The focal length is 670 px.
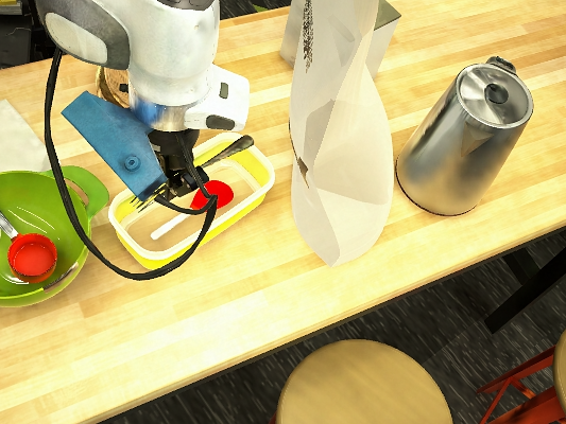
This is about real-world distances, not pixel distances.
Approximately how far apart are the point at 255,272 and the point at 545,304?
4.982 ft

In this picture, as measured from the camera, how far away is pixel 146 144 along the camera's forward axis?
0.70 meters

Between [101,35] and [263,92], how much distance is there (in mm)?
563

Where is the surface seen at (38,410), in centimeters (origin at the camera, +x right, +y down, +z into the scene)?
(-30.3, 24.7, 83.3)

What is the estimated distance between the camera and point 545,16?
1.41 meters

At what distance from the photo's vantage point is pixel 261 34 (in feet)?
4.06

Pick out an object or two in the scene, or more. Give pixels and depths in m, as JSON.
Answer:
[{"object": "silver metal pitcher", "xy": [452, 178], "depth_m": 1.010}, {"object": "translucent bag", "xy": [330, 107], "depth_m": 0.755}, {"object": "red measuring cup", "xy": [40, 254], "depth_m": 0.923}, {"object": "metal fork", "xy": [224, 154], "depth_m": 0.946}]

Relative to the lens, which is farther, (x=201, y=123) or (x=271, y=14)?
(x=271, y=14)

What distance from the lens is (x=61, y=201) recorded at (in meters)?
0.94

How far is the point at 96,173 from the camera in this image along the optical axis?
102.4 centimetres

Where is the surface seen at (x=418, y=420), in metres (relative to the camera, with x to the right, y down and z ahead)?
(0.252, 0.387, 1.235)

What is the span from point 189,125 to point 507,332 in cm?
167.6

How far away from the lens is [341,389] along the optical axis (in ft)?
4.07

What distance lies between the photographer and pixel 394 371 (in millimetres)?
1278

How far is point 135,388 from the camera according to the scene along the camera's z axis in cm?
86.6

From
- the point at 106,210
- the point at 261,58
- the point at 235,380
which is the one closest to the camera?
the point at 106,210

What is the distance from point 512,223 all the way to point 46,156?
2.476ft

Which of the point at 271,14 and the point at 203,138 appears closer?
the point at 203,138
